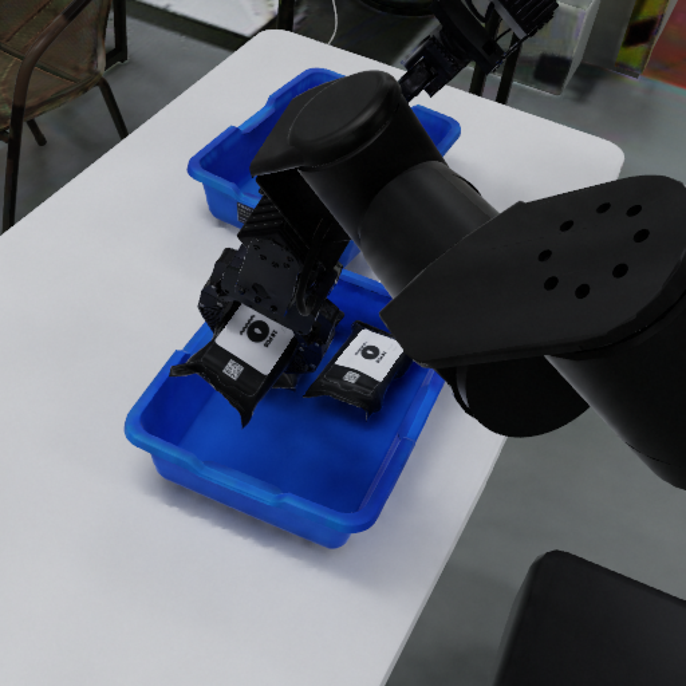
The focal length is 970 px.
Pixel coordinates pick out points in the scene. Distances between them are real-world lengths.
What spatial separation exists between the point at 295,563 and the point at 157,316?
343 mm

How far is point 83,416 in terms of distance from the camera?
95.4 cm

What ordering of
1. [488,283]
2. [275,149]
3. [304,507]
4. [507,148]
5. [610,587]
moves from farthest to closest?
[610,587]
[507,148]
[304,507]
[275,149]
[488,283]

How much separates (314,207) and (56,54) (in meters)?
1.71

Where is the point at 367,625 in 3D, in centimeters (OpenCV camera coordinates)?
(2.1, 24.1, 82.9)

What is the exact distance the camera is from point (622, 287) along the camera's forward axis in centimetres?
33.3

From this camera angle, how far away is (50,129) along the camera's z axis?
2624 millimetres

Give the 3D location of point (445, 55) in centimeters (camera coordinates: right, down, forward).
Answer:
(11.0, -31.0, 104.6)

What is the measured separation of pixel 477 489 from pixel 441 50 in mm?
471

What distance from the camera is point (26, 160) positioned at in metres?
2.51

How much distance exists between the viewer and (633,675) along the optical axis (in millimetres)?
1397

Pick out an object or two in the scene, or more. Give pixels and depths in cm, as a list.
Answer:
- black package [367,361]: 99.7 cm

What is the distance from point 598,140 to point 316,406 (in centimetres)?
71.4

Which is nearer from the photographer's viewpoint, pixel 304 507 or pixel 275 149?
pixel 275 149

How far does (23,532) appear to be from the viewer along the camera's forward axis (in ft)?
2.80

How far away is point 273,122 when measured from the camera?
128.3 cm

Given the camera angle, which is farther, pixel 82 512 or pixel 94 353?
pixel 94 353

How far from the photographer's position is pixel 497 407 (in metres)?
0.44
